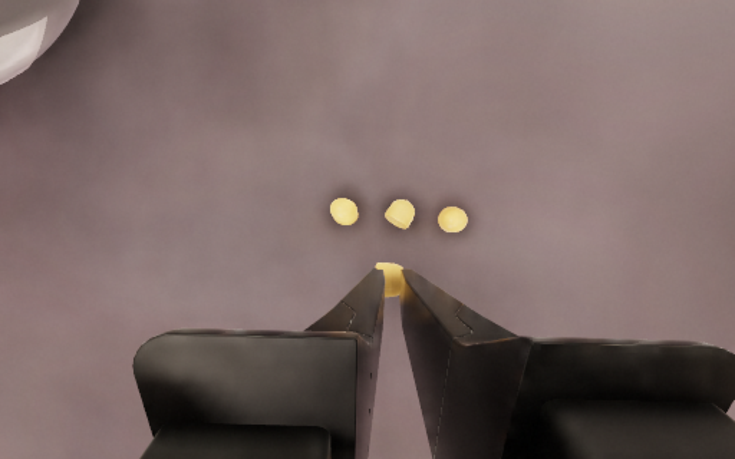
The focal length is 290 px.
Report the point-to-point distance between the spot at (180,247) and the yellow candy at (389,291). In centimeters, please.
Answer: ~11.8 cm
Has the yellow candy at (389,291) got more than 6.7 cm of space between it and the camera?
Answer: yes
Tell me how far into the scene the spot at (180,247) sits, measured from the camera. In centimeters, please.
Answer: ~15.1 cm
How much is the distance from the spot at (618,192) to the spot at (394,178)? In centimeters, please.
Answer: ~11.5 cm
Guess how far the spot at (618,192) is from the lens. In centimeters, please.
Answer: ~14.7 cm
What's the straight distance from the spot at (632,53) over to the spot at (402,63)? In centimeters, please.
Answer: ~11.5 cm
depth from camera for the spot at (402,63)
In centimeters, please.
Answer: ~14.5 cm
